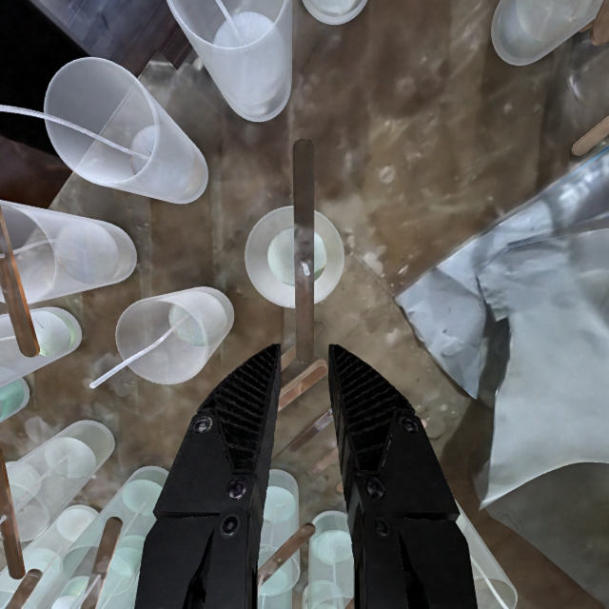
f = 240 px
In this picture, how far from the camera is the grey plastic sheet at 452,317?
20.5 cm
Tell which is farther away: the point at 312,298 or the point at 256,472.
the point at 312,298
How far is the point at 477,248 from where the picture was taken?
19.2 cm
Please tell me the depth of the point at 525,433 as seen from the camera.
15.5 cm
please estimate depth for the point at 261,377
10.1 cm
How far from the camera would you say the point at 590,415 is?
14.0 cm
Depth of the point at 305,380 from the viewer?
21.2 cm
